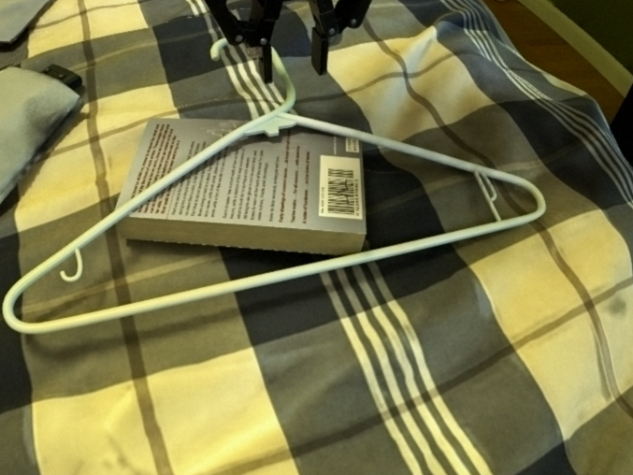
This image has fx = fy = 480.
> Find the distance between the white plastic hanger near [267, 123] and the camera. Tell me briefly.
Somewhere near 35.6 centimeters.
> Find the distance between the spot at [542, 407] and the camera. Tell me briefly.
Somewhere near 27.7 centimeters.
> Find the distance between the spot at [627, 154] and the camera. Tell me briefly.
Somewhere near 86.7 centimeters.
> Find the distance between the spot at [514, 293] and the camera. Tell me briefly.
Somewhere near 33.2 centimeters.
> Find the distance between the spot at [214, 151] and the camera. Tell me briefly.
Somewhere near 33.8 centimeters.
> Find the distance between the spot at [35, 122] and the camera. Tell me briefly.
Somewhere near 36.4 centimeters.
